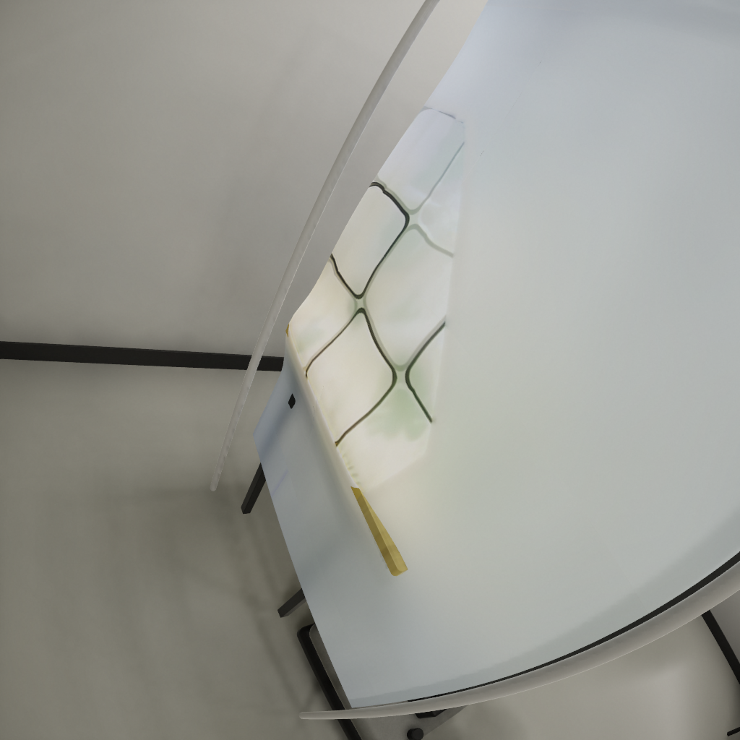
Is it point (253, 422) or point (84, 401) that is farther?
point (253, 422)

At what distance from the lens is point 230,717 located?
2.302ft

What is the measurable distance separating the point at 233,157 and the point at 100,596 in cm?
146.5

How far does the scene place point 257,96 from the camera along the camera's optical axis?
39.20 inches

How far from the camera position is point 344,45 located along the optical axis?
966 millimetres

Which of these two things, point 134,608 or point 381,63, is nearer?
point 134,608

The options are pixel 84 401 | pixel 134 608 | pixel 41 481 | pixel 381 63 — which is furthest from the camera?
pixel 84 401

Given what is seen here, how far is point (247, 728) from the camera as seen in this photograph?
0.696 m

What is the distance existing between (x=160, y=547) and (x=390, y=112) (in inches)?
68.26

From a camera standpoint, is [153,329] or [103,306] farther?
[153,329]

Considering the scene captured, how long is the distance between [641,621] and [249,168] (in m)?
1.617

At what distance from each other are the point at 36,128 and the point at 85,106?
181mm

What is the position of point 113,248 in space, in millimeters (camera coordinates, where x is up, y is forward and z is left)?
(441, 1123, 927)

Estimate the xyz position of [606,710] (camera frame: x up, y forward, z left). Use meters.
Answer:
(-1.651, 1.070, -1.149)

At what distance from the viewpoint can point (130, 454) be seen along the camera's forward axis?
3.910ft

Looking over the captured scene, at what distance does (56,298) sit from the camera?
3.652 feet

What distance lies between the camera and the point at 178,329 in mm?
1508

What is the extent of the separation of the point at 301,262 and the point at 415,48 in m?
1.002

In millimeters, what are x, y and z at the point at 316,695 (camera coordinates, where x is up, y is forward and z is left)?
(-991, 862, 164)

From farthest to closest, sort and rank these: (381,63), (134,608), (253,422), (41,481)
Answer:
(253,422)
(381,63)
(41,481)
(134,608)

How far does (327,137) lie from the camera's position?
1.212 metres

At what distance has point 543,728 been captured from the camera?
0.952 meters

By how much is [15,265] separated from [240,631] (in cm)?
147.9
